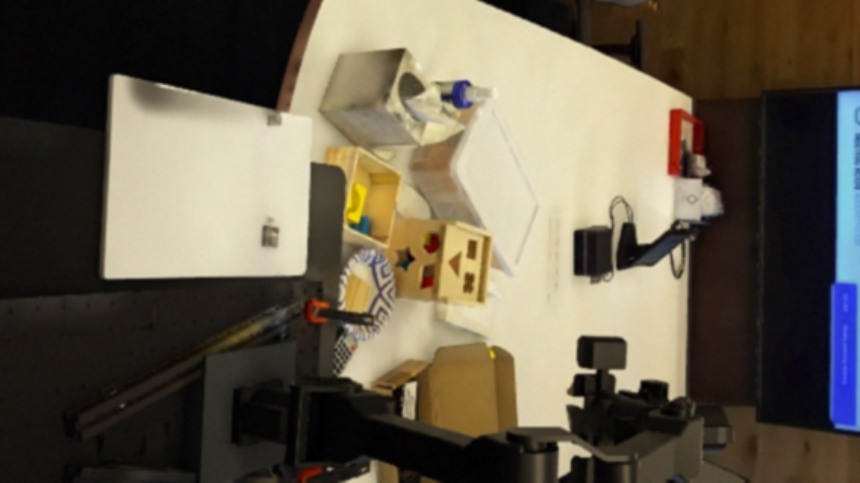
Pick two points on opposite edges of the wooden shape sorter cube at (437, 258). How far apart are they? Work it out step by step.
True span ≈ 14.1 cm
Edges: (433, 302), (441, 219)
Apparent span = √((441 − 433)² + (302 − 219)²) = 83 px
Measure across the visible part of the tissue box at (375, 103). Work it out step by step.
True span ≈ 15.8 cm
Edges: (375, 49), (375, 146)
Apparent span = 146 − 49 = 97 px
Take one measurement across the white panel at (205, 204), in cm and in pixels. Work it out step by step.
True span ≈ 19.9 cm
Edges: (202, 276), (211, 95)
Apparent span = √((211 − 202)² + (276 − 95)²) = 181 px
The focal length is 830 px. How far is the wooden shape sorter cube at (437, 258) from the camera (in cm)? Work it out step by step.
Distance = focal length × true span ÷ apparent span = 830 × 14.1 ÷ 83 = 141.0 cm
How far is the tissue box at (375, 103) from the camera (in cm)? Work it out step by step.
Distance = focal length × true span ÷ apparent span = 830 × 15.8 ÷ 97 = 135.2 cm
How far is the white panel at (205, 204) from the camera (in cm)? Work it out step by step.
Distance = focal length × true span ÷ apparent span = 830 × 19.9 ÷ 181 = 91.3 cm
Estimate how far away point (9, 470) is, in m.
0.72
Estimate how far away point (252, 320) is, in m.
0.96
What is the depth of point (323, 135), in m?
1.32
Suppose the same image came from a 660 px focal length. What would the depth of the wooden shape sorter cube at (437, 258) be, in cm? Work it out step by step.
Distance = focal length × true span ÷ apparent span = 660 × 14.1 ÷ 83 = 112.1 cm
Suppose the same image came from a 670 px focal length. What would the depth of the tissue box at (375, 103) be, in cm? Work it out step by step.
Distance = focal length × true span ÷ apparent span = 670 × 15.8 ÷ 97 = 109.1 cm
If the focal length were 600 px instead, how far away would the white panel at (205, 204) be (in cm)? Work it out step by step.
Distance = focal length × true span ÷ apparent span = 600 × 19.9 ÷ 181 = 66.0 cm
